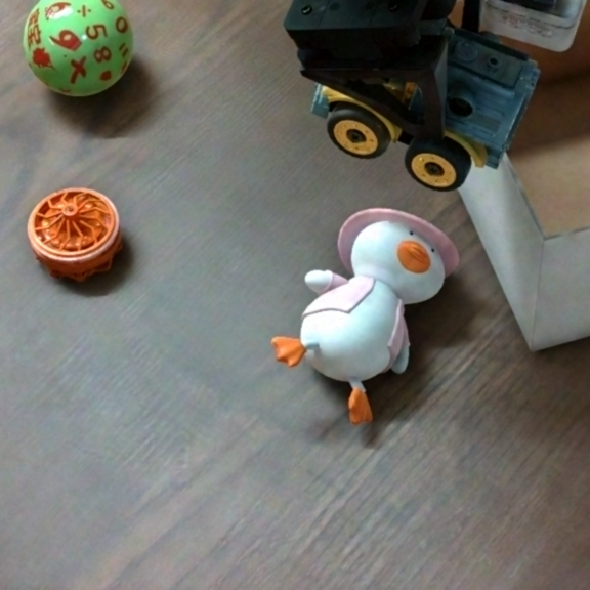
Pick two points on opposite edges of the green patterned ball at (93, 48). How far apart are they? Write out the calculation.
Real size ≈ 6.4 cm
Edge pixels: (23, 48), (132, 48)
Size in the image = 132 − 23 = 109 px
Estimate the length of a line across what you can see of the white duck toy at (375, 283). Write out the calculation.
Real size ≈ 9.9 cm
Edge pixels: (327, 375), (411, 215)
Size in the image = √((411 − 327)² + (375 − 215)²) = 181 px
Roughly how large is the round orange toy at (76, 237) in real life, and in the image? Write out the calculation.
Real size ≈ 5.4 cm
Edge pixels: (64, 189), (87, 279)
Size in the image = √((87 − 64)² + (279 − 189)²) = 93 px
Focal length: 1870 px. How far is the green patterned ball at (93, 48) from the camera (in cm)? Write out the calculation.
Distance from the camera = focal length × real size ÷ size in the image = 1870 × 6.4 ÷ 109 = 109.8 cm
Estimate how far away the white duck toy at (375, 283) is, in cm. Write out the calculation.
Distance from the camera = focal length × real size ÷ size in the image = 1870 × 9.9 ÷ 181 = 102.3 cm
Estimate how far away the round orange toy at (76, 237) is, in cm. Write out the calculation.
Distance from the camera = focal length × real size ÷ size in the image = 1870 × 5.4 ÷ 93 = 108.6 cm
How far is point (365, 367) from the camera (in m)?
0.99
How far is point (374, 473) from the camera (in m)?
0.99
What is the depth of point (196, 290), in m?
1.06
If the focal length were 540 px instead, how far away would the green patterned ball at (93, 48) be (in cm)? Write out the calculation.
Distance from the camera = focal length × real size ÷ size in the image = 540 × 6.4 ÷ 109 = 31.7 cm
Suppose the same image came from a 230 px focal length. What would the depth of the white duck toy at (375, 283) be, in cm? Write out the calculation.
Distance from the camera = focal length × real size ÷ size in the image = 230 × 9.9 ÷ 181 = 12.6 cm
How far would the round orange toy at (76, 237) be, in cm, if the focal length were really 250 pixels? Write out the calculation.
Distance from the camera = focal length × real size ÷ size in the image = 250 × 5.4 ÷ 93 = 14.5 cm
